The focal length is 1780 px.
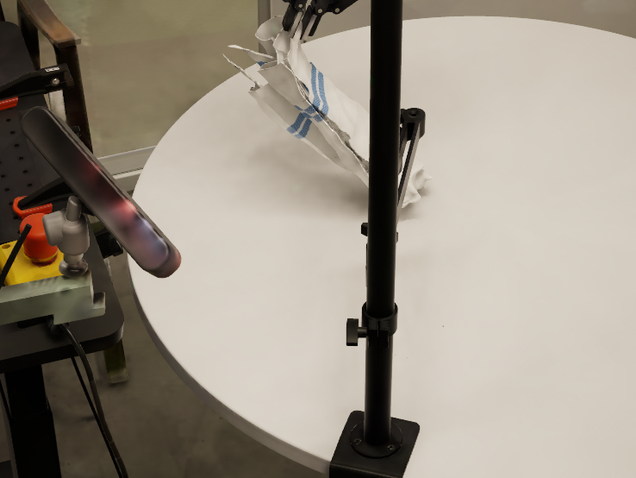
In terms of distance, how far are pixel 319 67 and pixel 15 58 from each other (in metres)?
0.445

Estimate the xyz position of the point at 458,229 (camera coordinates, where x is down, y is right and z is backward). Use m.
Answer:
(-0.011, 0.169, -2.151)

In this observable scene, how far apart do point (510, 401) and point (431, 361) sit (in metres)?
0.103

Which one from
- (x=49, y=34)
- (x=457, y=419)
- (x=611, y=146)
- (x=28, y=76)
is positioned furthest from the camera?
(x=49, y=34)

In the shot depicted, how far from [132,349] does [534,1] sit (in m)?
1.057

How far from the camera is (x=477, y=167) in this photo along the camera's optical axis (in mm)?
2245

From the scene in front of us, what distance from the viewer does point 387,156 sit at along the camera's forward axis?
1618 mm

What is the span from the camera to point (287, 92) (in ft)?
6.690

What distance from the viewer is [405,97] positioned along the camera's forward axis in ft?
7.756

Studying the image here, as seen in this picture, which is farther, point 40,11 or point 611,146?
point 40,11

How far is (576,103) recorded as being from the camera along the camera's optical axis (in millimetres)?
2351

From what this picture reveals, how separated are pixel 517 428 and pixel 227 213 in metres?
0.486

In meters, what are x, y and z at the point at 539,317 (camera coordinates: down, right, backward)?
(0.090, 0.252, -2.030)

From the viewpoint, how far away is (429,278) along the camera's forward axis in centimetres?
208.3

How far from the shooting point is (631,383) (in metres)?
1.948

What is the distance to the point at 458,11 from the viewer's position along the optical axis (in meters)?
3.377

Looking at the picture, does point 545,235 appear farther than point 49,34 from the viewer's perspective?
No
